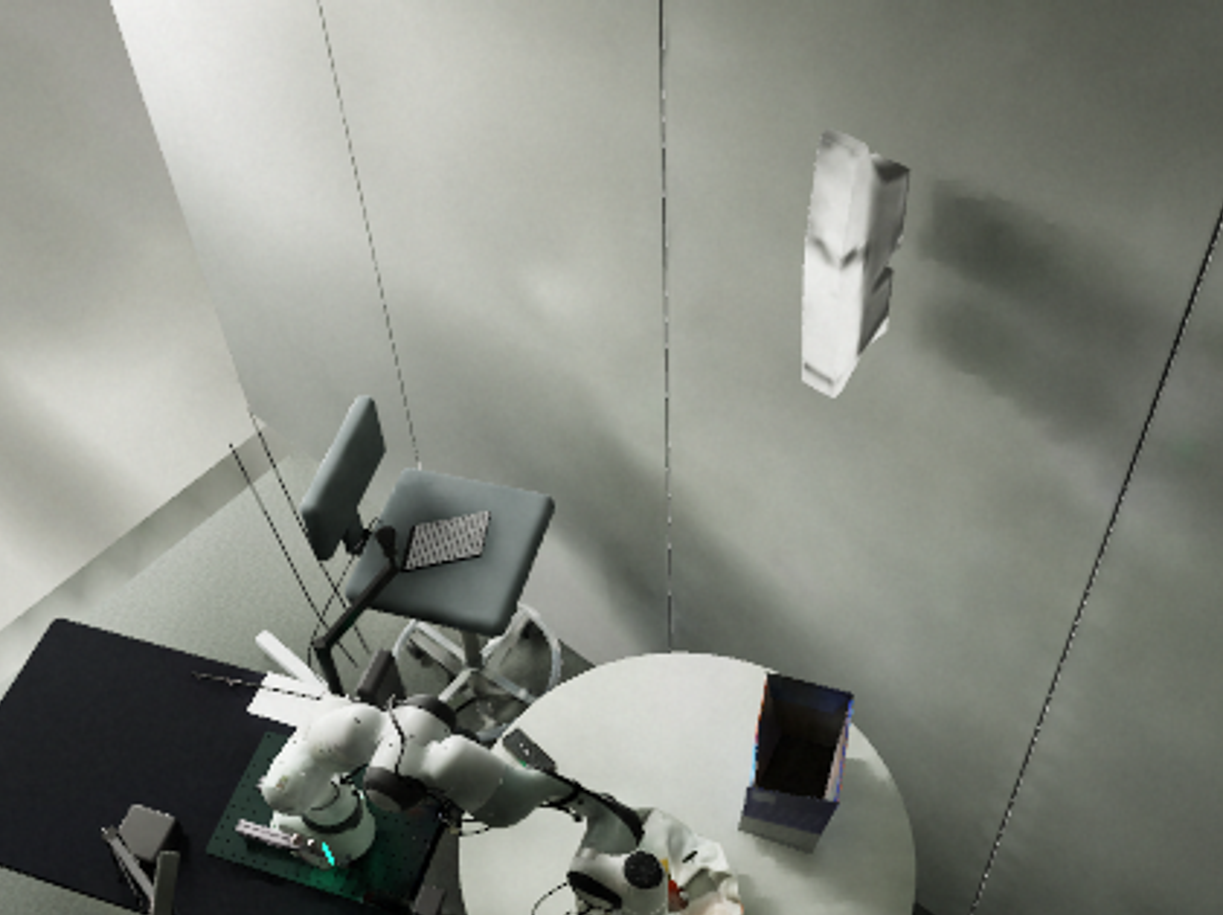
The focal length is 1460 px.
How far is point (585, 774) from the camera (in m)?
3.074
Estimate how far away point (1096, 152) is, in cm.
206.7
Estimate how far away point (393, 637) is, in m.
4.647
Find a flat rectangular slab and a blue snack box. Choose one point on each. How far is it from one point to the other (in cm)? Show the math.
Flat rectangular slab: at (437, 547), depth ≈ 375.0 cm
Blue snack box: at (800, 759), depth ≈ 304.1 cm
Difference across the image ≈ 88.0 cm
Depth difference = 375.0 − 304.1 = 70.9 cm
Distance = √(difference across the image² + depth difference²) = √(88.0² + 70.9²) = 113.0 cm
